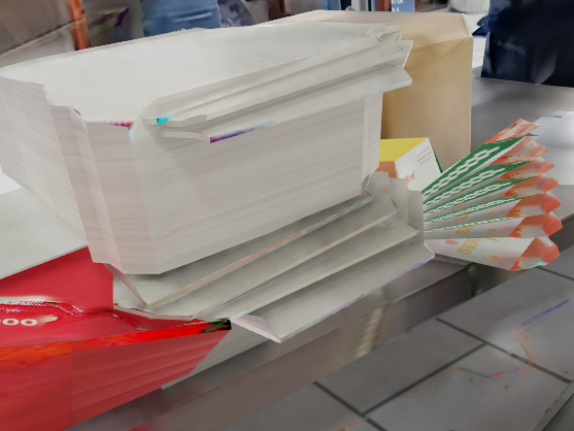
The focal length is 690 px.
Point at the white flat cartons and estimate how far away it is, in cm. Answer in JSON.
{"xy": [246, 95], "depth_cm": 44.8}
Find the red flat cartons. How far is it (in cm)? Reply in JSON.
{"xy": [26, 399], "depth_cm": 47.1}
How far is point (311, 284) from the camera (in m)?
0.526
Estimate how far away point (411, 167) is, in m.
0.722
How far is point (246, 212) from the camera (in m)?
0.512
